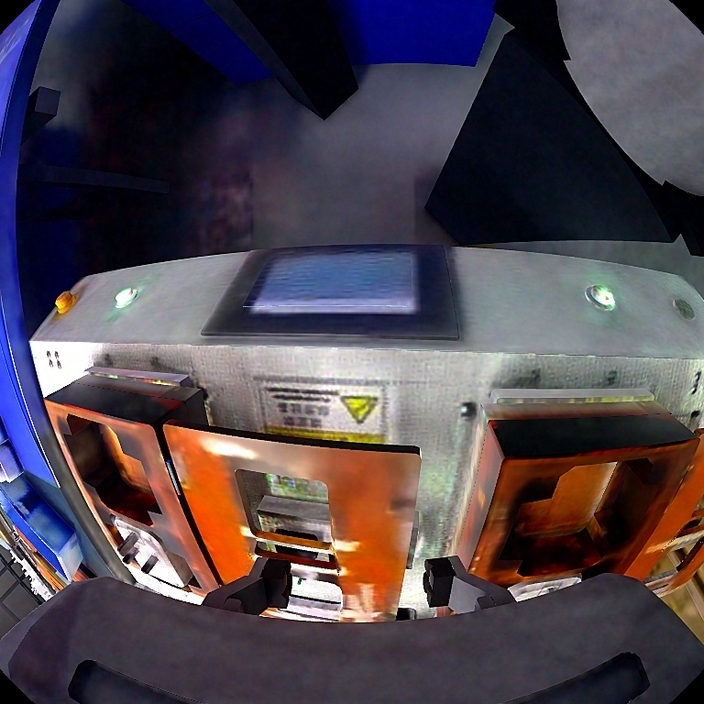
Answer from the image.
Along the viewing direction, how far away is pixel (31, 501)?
~286 mm
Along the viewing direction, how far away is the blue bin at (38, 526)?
~264 mm
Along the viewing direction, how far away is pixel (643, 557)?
~131 mm
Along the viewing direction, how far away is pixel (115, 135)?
~833 mm
